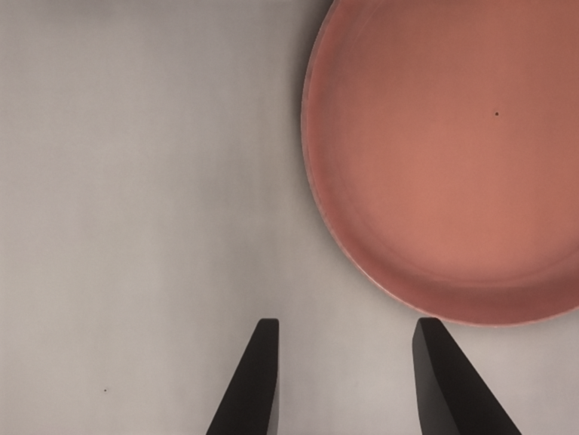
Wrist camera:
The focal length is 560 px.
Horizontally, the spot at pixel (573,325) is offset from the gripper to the right.
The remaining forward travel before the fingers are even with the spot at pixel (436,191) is 14.2 centimeters.
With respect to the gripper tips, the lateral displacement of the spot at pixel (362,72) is 2.3 centimeters right.
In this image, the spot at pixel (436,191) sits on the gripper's right.
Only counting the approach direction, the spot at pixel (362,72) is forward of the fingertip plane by 17.3 centimeters.
